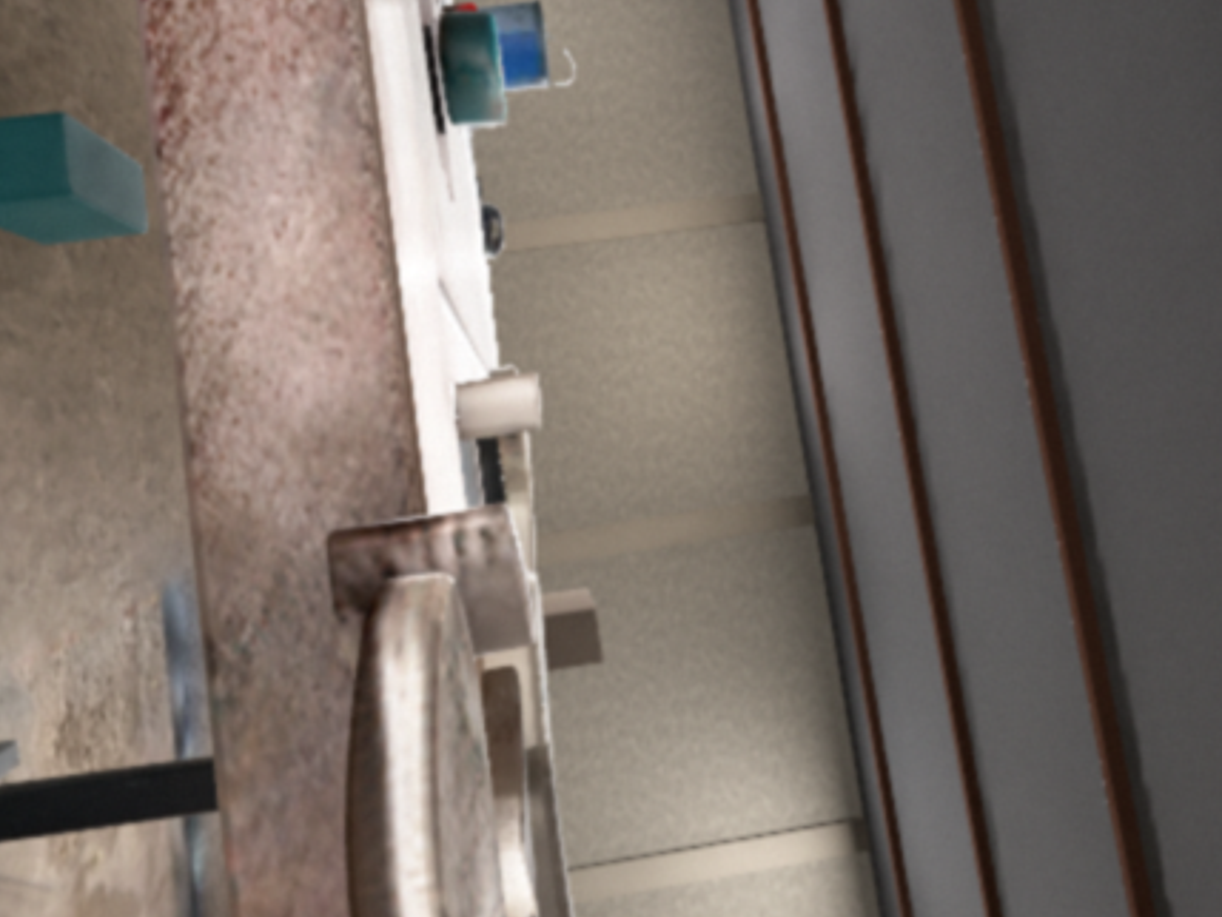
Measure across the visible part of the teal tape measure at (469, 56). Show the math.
True span ≈ 6.7 cm
Edges: (464, 2), (476, 124)
Span in pixels = √((476 - 464)² + (124 - 2)²) = 123 px
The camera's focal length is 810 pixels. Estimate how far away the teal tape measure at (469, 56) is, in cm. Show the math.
Distance from the camera = focal length · true span / span in pixels = 810 · 6.7 / 123 = 44.1 cm
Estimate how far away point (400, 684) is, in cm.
9.4
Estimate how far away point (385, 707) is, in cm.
9.3
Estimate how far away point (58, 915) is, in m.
1.540
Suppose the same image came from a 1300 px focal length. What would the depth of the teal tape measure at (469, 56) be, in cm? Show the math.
Distance from the camera = focal length · true span / span in pixels = 1300 · 6.7 / 123 = 70.8 cm
